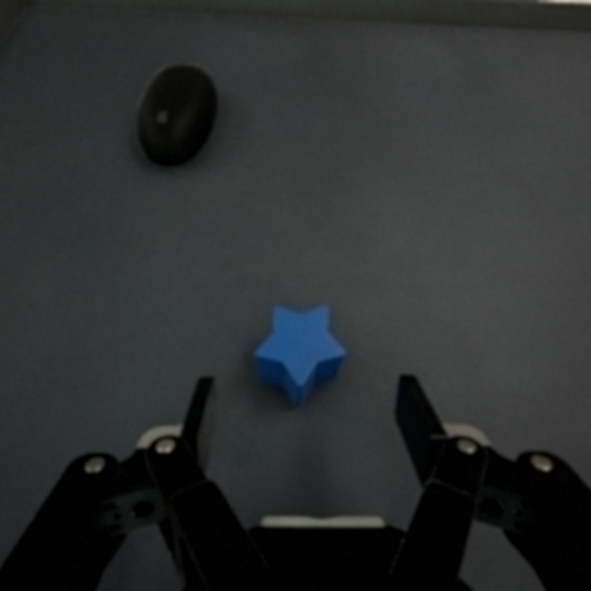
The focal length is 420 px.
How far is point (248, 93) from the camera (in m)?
0.354
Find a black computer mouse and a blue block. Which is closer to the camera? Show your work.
Black computer mouse: pixel (177, 125), depth ~ 29.5 cm
Blue block: pixel (291, 367), depth ~ 19.4 cm
Comparison: 19.4 < 29.5
Closer to the camera: blue block
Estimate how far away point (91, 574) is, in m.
0.109
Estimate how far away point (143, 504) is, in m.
0.117
